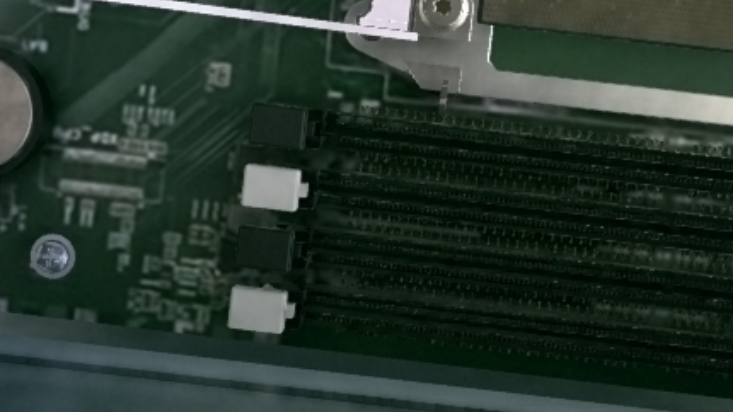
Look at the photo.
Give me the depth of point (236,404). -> 25.6 centimetres
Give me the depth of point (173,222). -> 27.6 centimetres
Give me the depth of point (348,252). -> 27.3 centimetres
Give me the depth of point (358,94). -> 27.2 centimetres
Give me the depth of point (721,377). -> 27.1 centimetres
